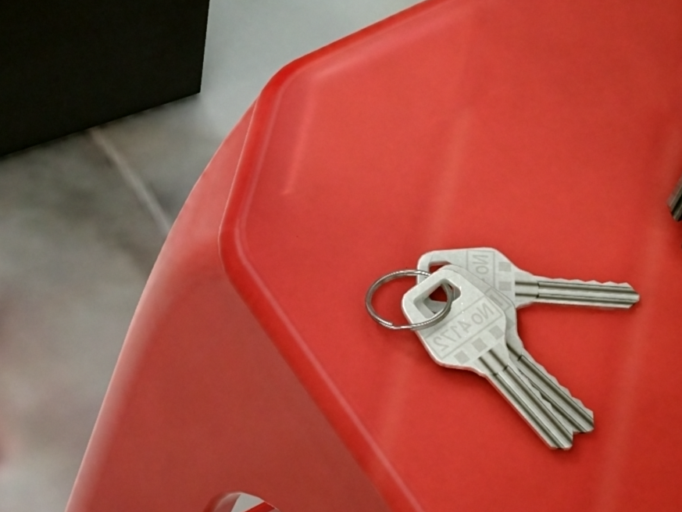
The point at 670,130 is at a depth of 712 mm.
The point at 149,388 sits 755 mm from the camera.
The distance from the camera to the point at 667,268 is 691 mm.
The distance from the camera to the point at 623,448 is 664 mm.
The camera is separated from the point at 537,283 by 683 mm.
